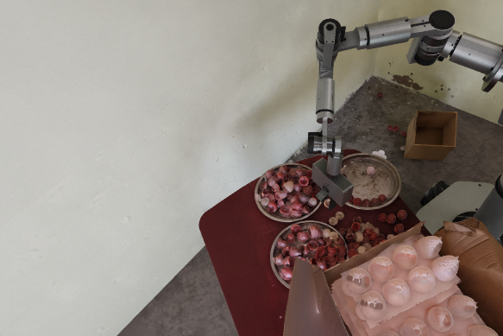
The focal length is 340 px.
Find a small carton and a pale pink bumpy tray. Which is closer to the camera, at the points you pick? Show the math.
Small carton: at (424, 126), depth ≈ 237.9 cm
Pale pink bumpy tray: at (413, 260), depth ≈ 89.5 cm
Compare the depths: 89.5 < 237.9
Closer: pale pink bumpy tray
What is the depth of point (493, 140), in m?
2.264
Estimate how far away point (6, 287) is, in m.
1.193
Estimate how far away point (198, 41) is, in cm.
131.5
